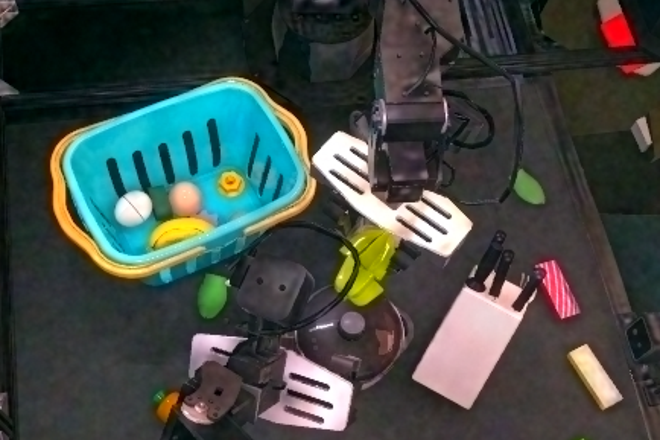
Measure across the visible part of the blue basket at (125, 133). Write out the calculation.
Real span ≈ 28.8 cm
Edges: (60, 228), (307, 139)
Apparent span = √((307 - 60)² + (228 - 139)²) = 263 px
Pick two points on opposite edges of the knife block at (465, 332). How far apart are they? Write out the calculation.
Real span ≈ 7.3 cm
Edges: (442, 319), (501, 353)
Apparent span = √((501 - 442)² + (353 - 319)²) = 68 px
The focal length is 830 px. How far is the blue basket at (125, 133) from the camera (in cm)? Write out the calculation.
Distance = focal length × real span / apparent span = 830 × 28.8 / 263 = 90.9 cm
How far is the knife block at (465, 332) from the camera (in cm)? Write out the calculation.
Distance = focal length × real span / apparent span = 830 × 7.3 / 68 = 89.1 cm
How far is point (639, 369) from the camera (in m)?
1.00
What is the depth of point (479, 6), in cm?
120.8
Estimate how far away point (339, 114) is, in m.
1.11
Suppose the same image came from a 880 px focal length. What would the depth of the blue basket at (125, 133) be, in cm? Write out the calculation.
Distance = focal length × real span / apparent span = 880 × 28.8 / 263 = 96.4 cm
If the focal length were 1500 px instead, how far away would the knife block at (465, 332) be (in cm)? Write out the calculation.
Distance = focal length × real span / apparent span = 1500 × 7.3 / 68 = 161.0 cm
